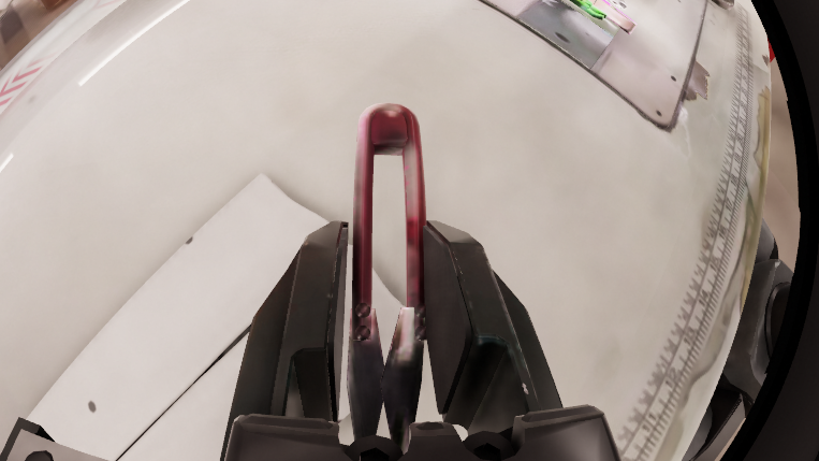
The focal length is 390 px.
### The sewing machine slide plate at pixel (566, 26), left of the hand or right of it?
right

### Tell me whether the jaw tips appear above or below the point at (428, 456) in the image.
Above

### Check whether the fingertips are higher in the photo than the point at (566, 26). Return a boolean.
False

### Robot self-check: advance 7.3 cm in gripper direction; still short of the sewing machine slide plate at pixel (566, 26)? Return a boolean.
True

